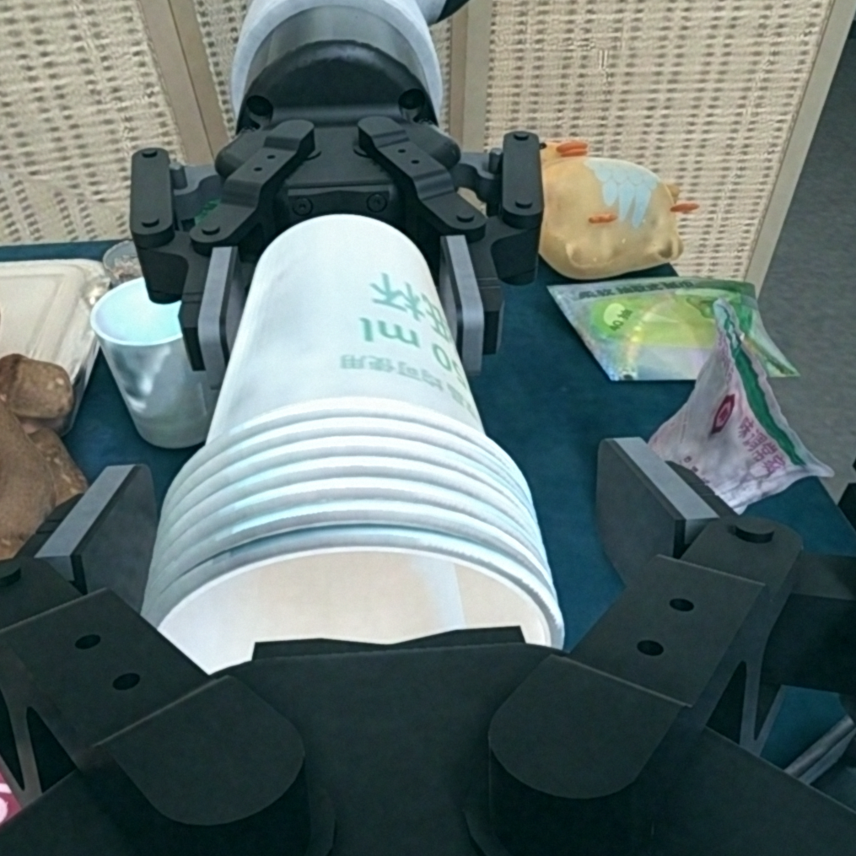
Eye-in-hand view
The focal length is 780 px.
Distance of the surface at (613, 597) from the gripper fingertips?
Roughly 337 millimetres
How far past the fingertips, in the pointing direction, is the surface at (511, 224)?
Roughly 84 millimetres
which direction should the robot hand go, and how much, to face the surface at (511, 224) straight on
41 millimetres to the right; 44 millimetres up
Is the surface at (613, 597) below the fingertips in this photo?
Yes
